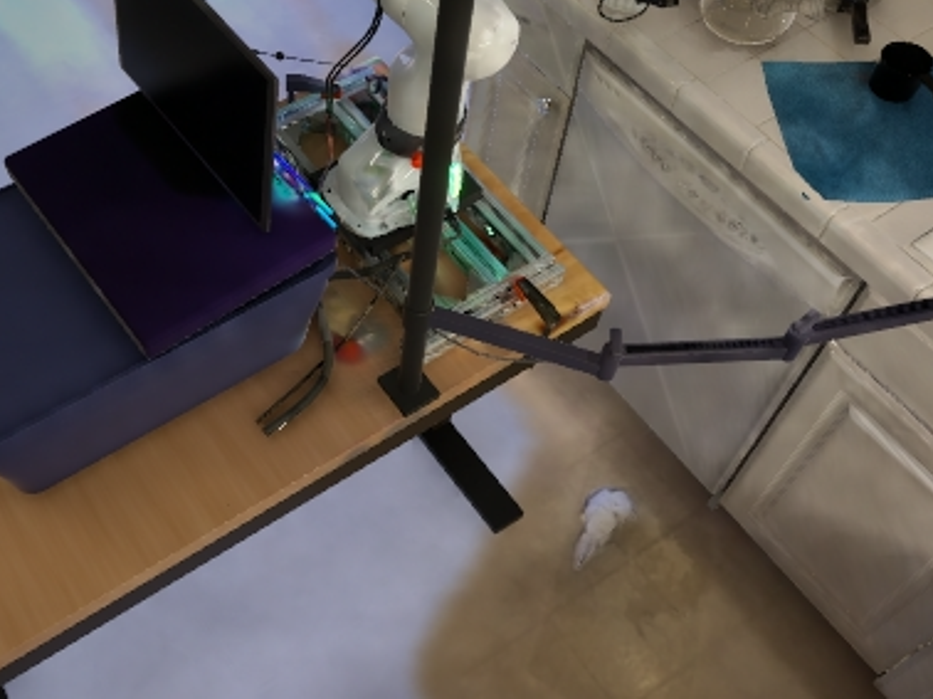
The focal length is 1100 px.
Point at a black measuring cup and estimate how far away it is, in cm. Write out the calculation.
Location: (894, 75)
Edge pixels: (908, 41), (908, 100)
Apparent size = 100 − 41 = 59 px
Real size ≈ 9.3 cm
Distance = focal length × real size ÷ apparent size = 1100 × 9.3 ÷ 59 = 173.4 cm
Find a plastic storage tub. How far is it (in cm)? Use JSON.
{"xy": [3, 354], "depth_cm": 135.5}
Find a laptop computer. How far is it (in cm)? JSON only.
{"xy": [119, 179], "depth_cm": 145.4}
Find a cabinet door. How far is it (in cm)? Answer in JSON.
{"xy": [865, 556], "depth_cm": 189.0}
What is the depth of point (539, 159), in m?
2.199
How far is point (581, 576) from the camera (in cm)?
223.3
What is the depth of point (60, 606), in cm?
137.3
